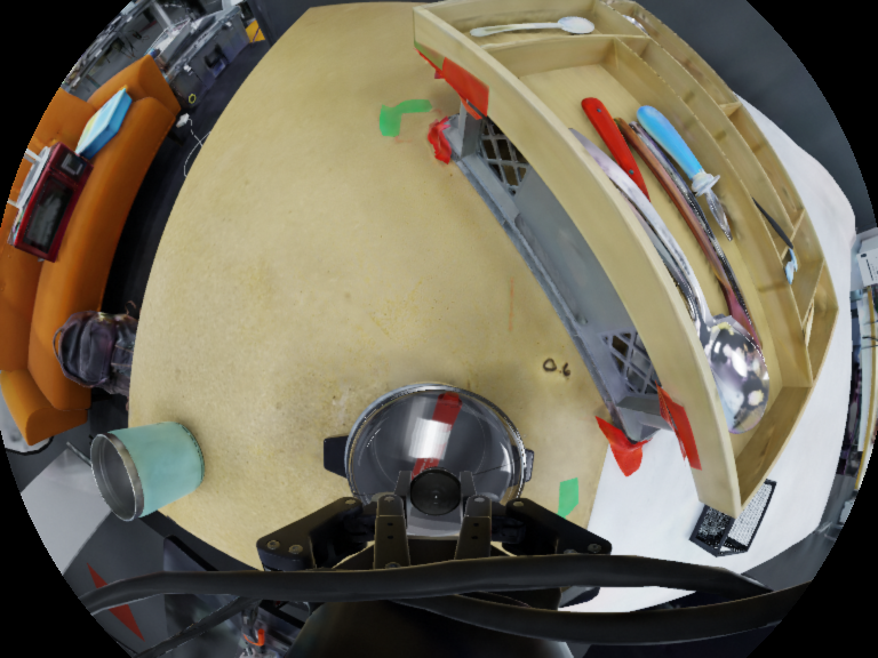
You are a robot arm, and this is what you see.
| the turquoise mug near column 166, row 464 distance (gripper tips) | 267 millimeters |
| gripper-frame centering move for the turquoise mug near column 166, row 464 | 264 millimeters left, 33 millimeters down |
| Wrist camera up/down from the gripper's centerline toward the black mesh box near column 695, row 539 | Down |
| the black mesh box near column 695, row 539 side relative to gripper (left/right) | Right |
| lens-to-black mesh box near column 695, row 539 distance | 242 millimeters |
